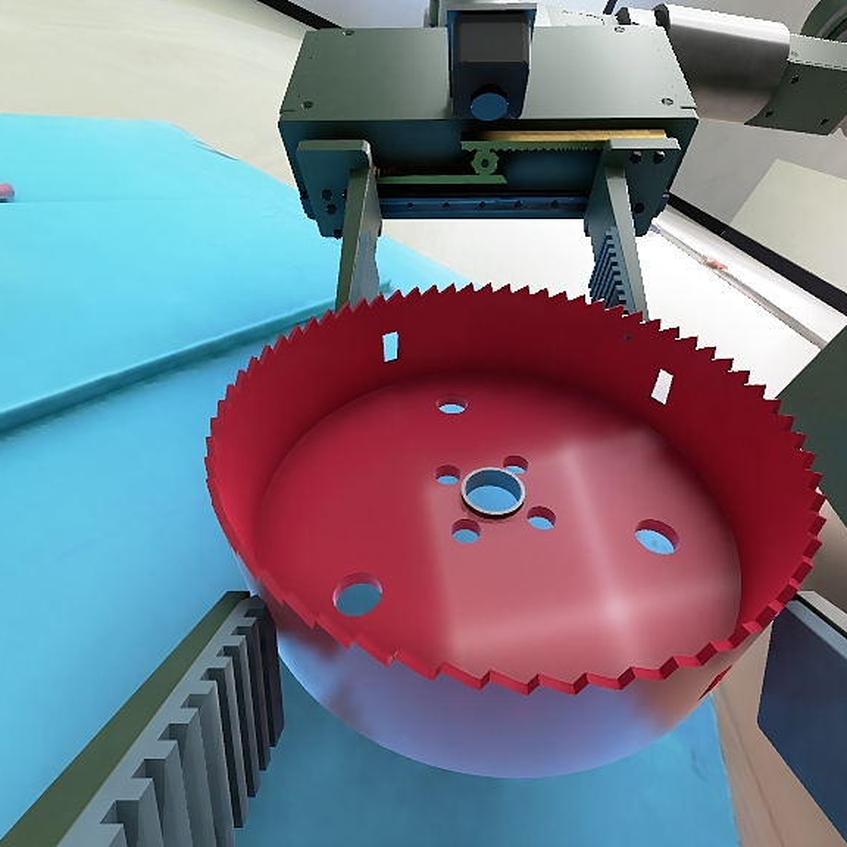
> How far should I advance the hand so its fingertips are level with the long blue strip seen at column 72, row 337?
123 mm more.
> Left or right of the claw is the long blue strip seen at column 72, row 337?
Left for the long blue strip seen at column 72, row 337.
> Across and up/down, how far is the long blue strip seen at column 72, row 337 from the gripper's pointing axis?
You'd move 158 mm to the left and 46 mm up.
